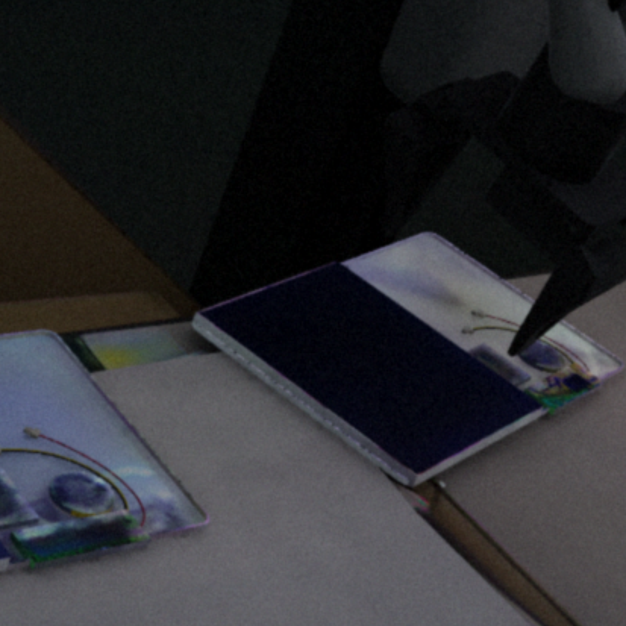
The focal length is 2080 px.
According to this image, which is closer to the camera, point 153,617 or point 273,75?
point 153,617

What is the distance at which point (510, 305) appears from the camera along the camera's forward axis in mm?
1235

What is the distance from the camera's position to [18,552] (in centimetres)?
89.1

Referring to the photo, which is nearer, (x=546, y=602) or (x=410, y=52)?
(x=546, y=602)

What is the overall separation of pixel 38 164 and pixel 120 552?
524 millimetres

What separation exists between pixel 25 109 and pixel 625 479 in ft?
6.10

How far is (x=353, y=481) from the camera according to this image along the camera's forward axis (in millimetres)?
1019

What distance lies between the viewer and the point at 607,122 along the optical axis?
97.5 cm

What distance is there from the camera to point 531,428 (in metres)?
1.13

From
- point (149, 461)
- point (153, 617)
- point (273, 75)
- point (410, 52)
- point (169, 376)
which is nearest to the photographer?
point (153, 617)

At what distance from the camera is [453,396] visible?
1.10 metres

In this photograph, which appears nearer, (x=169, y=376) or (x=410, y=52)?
(x=169, y=376)

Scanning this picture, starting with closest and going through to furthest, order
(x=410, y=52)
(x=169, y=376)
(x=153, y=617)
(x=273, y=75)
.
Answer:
(x=153, y=617) < (x=169, y=376) < (x=410, y=52) < (x=273, y=75)

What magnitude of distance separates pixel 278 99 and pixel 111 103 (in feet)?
4.41

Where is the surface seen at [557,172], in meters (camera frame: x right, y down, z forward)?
(0.117, -0.067, 0.991)

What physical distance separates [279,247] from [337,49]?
6.80 inches

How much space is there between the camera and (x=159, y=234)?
2.69 metres

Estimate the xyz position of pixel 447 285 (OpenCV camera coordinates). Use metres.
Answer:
(0.080, -0.016, 1.227)

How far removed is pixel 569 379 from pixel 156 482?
0.30 meters

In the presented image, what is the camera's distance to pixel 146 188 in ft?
9.13

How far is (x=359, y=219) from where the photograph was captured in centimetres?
165.0

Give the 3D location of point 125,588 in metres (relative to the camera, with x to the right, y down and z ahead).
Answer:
(-0.081, 0.118, 0.897)

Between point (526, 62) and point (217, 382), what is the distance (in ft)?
1.64
